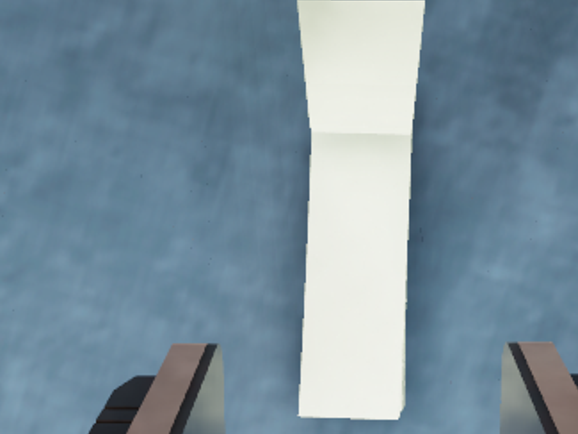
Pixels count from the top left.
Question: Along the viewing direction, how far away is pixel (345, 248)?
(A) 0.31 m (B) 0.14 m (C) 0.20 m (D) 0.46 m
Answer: (C) 0.20 m

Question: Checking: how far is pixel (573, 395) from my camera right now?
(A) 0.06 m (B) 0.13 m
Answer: (B) 0.13 m

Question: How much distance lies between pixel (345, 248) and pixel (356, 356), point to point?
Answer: 0.02 m

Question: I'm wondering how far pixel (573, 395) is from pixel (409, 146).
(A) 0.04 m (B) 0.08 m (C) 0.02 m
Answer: (B) 0.08 m

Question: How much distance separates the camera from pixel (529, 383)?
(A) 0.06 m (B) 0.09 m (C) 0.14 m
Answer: (C) 0.14 m

